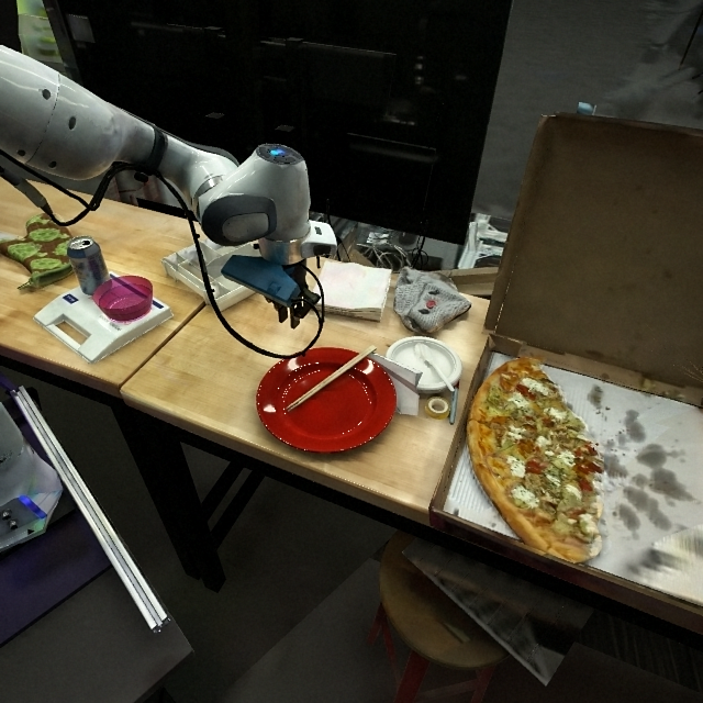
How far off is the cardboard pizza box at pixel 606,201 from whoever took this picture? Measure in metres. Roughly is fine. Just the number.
0.91

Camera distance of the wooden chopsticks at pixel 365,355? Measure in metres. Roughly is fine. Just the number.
1.02

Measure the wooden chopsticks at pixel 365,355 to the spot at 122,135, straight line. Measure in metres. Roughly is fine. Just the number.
0.57

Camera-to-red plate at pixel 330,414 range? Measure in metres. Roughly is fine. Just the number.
0.94

